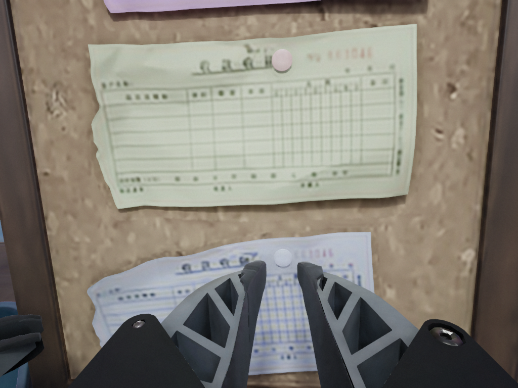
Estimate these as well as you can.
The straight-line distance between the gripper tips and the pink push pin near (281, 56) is 0.110 meters.
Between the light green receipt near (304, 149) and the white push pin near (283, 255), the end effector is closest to the white push pin.
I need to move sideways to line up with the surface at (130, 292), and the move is 0.086 meters to the left.
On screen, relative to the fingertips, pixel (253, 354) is lower.
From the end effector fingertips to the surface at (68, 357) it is 0.160 meters.
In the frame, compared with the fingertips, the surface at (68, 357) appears lower.
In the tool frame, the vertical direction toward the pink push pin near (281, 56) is up.
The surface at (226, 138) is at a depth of 0.137 meters.
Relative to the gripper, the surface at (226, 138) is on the left.
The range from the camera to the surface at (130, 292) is 0.150 meters.
